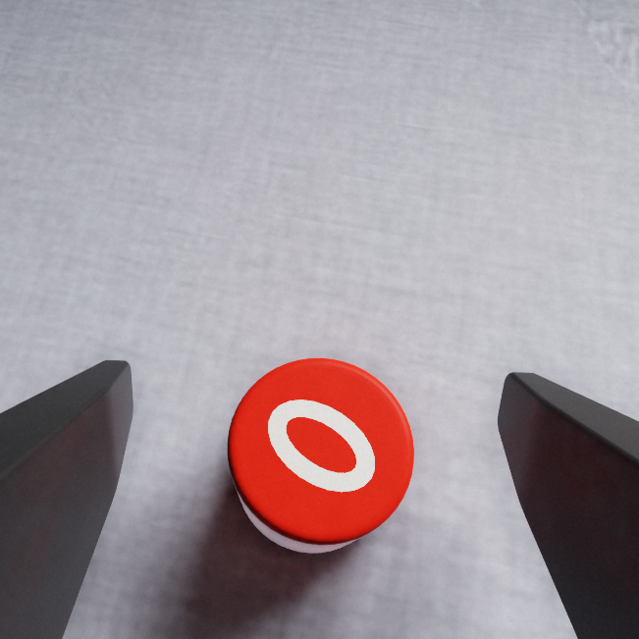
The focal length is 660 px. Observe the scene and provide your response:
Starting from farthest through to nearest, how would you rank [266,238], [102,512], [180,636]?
[266,238] → [180,636] → [102,512]

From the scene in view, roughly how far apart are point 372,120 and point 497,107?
3.0 cm

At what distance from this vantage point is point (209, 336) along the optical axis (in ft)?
0.443

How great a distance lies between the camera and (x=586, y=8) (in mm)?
175

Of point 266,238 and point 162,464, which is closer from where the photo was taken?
point 162,464

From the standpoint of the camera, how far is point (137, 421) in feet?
0.418

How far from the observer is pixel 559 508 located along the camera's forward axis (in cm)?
9.2

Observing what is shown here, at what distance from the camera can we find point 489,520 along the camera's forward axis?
4.94 inches

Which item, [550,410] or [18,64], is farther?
[18,64]

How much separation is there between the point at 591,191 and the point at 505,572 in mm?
86

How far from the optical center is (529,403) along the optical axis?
0.100 metres

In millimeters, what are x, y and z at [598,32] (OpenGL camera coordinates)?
(69, 72, -173)

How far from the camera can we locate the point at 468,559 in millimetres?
123

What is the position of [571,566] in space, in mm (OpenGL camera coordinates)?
(33, -32, -90)

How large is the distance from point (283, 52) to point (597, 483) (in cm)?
12.6

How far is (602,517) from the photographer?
83 mm

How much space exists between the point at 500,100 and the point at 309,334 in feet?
0.250
